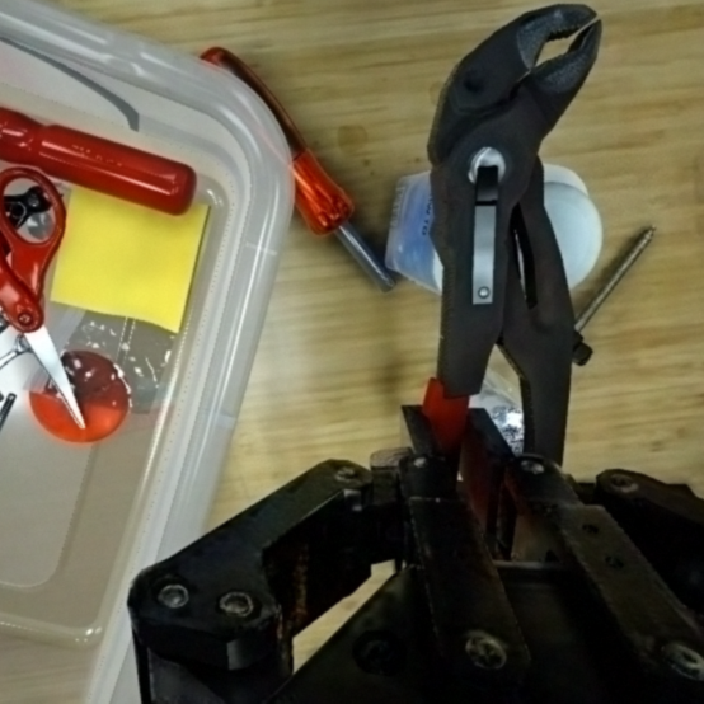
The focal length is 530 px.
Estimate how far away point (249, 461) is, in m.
0.354
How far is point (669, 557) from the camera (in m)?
0.112
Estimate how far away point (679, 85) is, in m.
0.315
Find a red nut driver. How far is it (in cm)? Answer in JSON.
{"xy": [106, 164], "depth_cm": 27.1}
